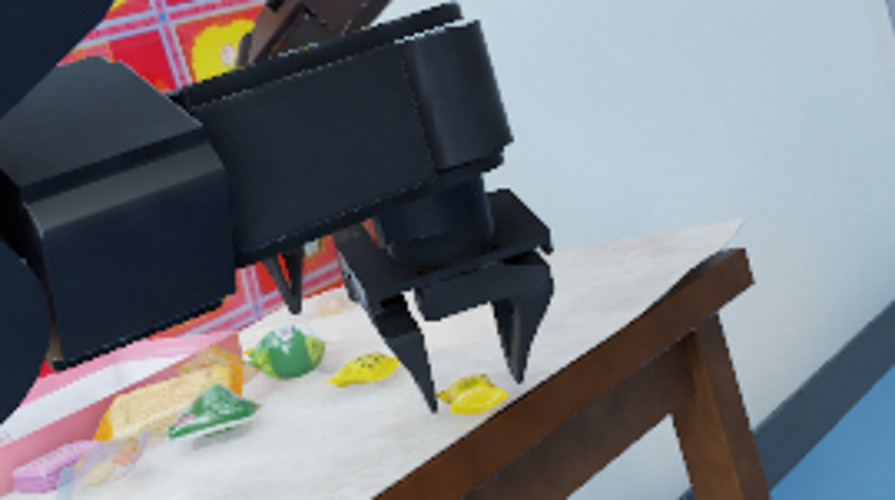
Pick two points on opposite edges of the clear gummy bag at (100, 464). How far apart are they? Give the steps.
True size ~ 6.4 cm
Opposite edges: (56, 487), (145, 443)
Size in the image = sqrt((145 - 56)**2 + (487 - 443)**2) = 99 px
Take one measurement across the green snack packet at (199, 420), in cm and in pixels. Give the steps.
True size ~ 5.3 cm
Opposite edges: (169, 439), (239, 397)
Size in the image = sqrt((239 - 169)**2 + (439 - 397)**2) = 82 px
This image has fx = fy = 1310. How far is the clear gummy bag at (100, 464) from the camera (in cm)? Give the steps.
Distance = focal length * true size / size in the image = 1310 * 6.4 / 99 = 84.7 cm
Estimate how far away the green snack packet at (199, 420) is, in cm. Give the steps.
Distance = focal length * true size / size in the image = 1310 * 5.3 / 82 = 84.7 cm
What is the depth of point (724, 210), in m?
1.995
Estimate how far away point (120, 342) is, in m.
0.525
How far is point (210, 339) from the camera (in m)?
1.075
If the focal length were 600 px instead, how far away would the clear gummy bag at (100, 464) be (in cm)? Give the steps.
Distance = focal length * true size / size in the image = 600 * 6.4 / 99 = 38.8 cm
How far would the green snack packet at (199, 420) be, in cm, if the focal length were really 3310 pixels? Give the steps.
Distance = focal length * true size / size in the image = 3310 * 5.3 / 82 = 213.9 cm
